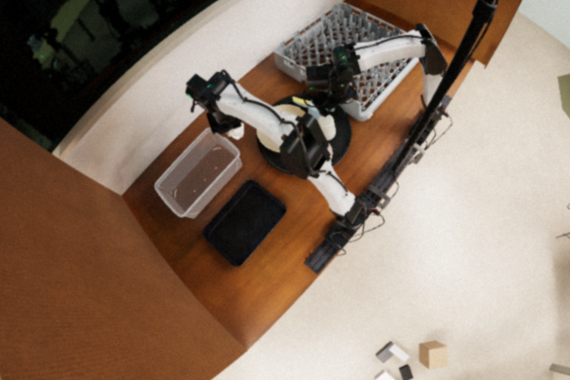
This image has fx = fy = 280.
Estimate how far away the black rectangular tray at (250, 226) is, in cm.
97.1
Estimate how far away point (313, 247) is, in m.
0.89
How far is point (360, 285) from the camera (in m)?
1.49
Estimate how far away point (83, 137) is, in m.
0.73
